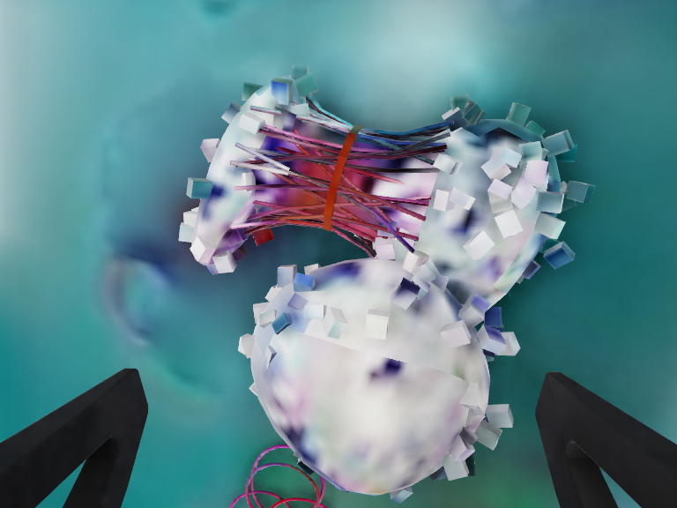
Q1. Which is the more faraway one, the surface at (111, 149) or the surface at (353, 137)?
A1. The surface at (111, 149)

Q2. Check which of the surface at (433, 116) and the surface at (104, 369) is farther from the camera.
A2. The surface at (104, 369)

Q3. How far away from the viewer does the surface at (426, 92) sit (inches)?
A3. 5.3 inches

Q4. Do you think the surface at (556, 187) or the surface at (123, 52) is closer to the camera?
A4. The surface at (556, 187)

Q5. Q: distance between the surface at (353, 137) and the surface at (111, 149) (inches)?
A5. 3.9 inches

